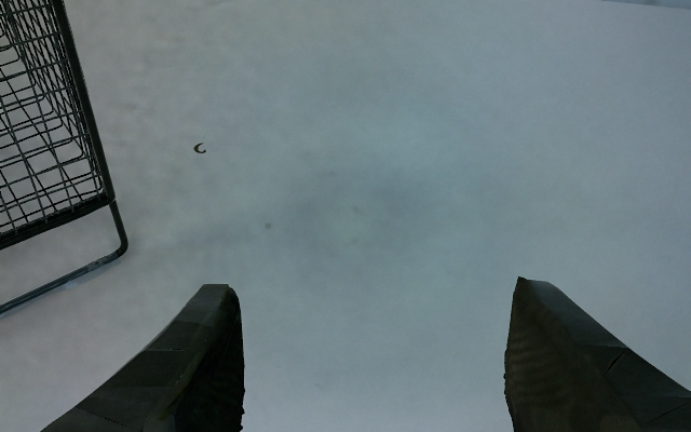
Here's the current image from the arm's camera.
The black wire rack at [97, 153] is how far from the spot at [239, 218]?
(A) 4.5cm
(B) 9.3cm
B
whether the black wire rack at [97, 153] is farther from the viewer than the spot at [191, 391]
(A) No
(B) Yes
B
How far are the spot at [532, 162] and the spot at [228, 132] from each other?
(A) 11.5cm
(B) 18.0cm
B
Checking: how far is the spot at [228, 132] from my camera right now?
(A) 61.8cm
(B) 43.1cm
B
